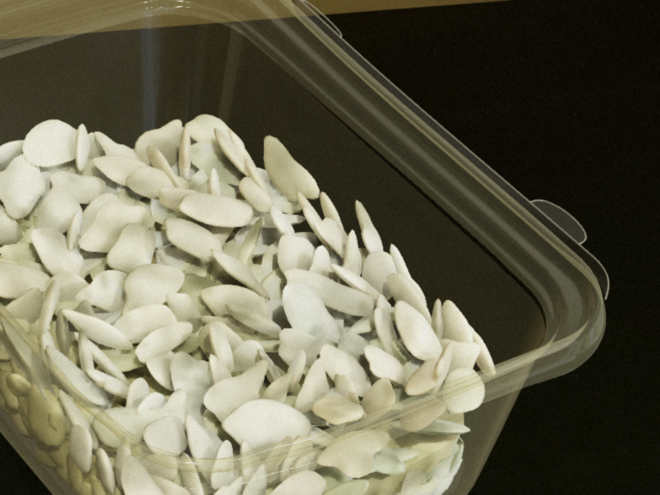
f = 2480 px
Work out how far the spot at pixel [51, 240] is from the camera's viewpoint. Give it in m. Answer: 0.637m
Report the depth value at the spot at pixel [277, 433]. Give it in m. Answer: 0.585m
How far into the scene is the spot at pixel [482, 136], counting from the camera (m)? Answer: 0.741m
